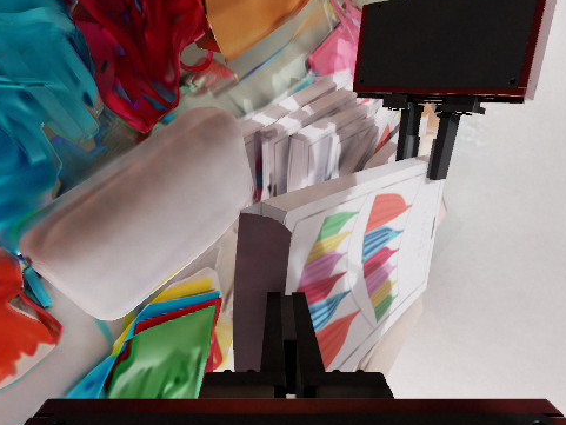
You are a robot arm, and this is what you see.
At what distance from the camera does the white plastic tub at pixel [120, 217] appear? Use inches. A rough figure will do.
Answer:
Approx. 11 in
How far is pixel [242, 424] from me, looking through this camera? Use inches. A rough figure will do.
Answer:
Approx. 4 in
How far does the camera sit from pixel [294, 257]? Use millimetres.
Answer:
Approx. 220 mm
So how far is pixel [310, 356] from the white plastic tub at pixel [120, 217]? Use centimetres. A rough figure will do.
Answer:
Approx. 20 cm
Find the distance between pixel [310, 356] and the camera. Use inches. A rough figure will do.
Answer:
Approx. 5 in
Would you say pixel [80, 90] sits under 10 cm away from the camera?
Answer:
No
